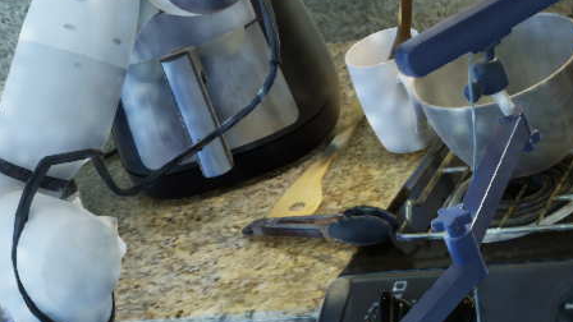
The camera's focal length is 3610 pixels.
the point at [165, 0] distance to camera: 3.48 meters.
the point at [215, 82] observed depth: 4.17 meters.
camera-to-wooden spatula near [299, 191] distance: 4.16 meters.
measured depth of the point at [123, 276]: 4.14 meters.
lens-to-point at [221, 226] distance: 4.17 meters.
